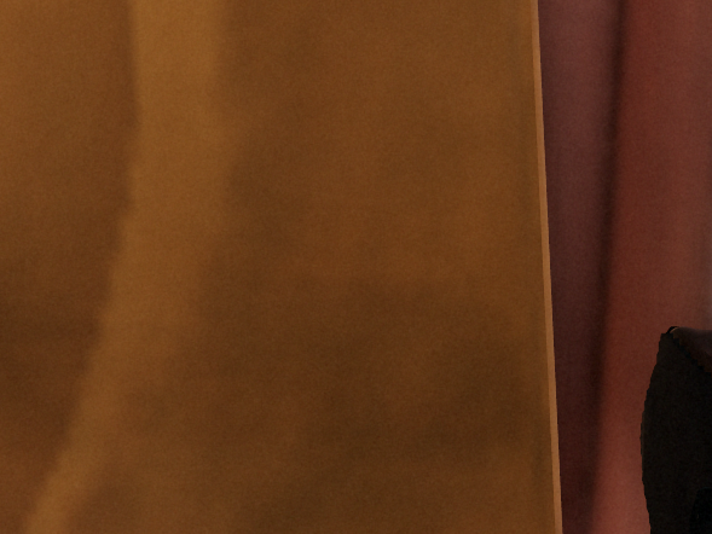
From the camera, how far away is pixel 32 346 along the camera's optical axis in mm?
100

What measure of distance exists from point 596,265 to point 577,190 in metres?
0.010

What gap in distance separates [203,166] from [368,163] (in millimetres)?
17

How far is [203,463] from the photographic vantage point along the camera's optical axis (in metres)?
0.102

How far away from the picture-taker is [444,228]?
0.335 feet

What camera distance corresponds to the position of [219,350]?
0.101 metres

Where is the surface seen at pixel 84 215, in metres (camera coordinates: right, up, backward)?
(-0.028, 0.005, -0.099)

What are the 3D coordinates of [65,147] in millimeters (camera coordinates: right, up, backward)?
(-29, 12, -99)

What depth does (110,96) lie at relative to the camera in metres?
0.099

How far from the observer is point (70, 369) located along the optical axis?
0.100 m

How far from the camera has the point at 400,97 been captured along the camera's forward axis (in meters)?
0.101

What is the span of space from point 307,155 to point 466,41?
0.020 meters

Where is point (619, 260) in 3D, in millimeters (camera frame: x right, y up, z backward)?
(33, 1, -129)

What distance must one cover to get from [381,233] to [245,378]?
0.067ft

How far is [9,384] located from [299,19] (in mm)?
47

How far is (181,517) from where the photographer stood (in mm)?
102

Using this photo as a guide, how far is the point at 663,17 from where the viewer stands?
121mm
